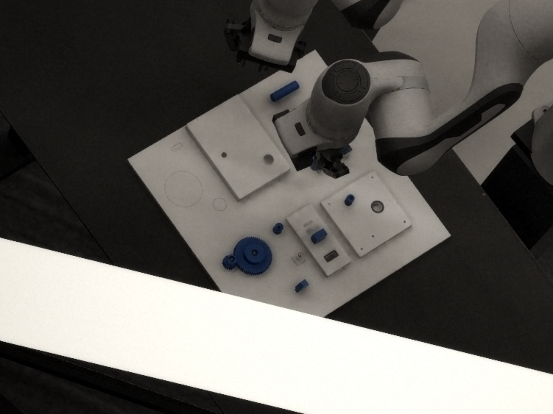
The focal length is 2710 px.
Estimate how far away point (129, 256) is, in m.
4.27
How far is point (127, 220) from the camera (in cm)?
428.8
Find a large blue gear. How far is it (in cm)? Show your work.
Pixel: (249, 243)
Edges: (247, 237), (259, 274)
Span in pixels = √((259 - 247)² + (274 - 237)²) = 39 px
Actual span ≈ 6.5 cm
Distance from the camera = focal length · actual span / span in pixels = 2710 · 6.5 / 39 = 451.7 cm
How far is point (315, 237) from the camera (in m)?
4.33
